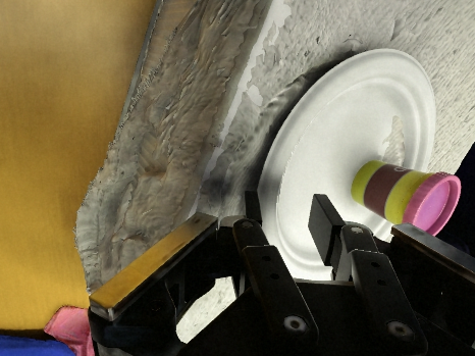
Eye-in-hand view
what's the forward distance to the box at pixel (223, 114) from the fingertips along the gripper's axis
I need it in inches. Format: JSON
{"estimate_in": 0.2}
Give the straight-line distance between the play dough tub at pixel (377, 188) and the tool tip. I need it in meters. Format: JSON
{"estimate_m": 0.091}
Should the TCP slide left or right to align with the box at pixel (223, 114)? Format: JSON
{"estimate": "left"}
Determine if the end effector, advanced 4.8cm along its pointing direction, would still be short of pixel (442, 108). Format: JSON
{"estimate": true}
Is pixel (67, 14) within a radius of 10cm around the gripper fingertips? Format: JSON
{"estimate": false}
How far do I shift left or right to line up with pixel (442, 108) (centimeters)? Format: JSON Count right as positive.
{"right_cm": 14.6}
